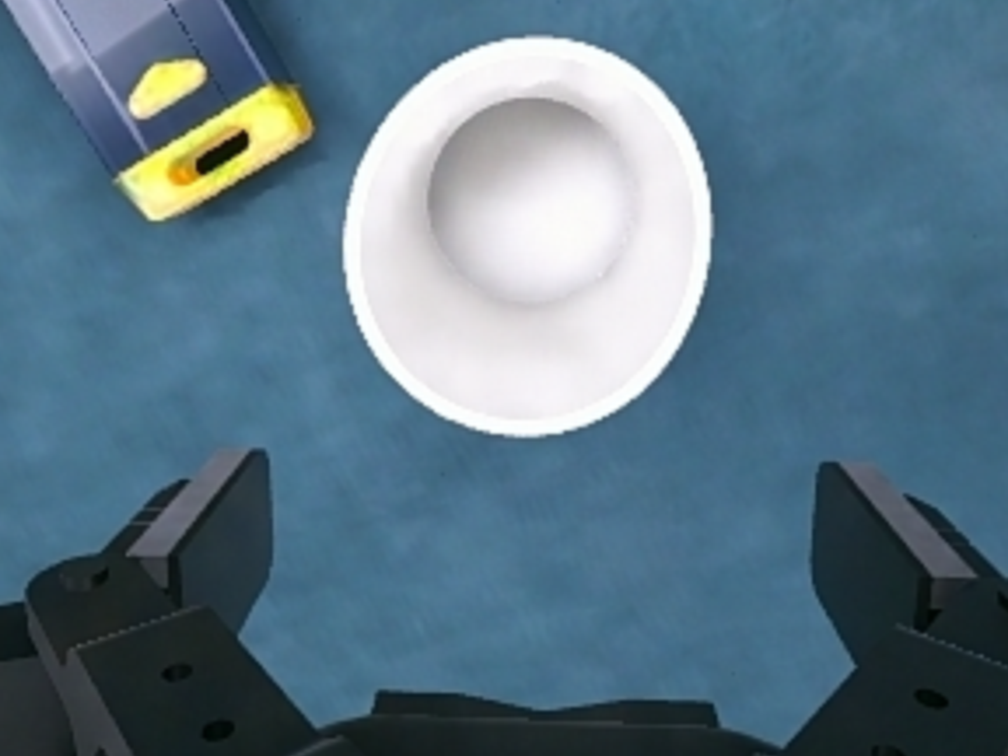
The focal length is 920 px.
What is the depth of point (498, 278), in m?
0.247
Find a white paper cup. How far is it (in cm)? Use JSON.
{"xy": [554, 309], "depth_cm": 23.9}
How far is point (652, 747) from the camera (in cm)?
7.7
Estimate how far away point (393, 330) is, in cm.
18.2
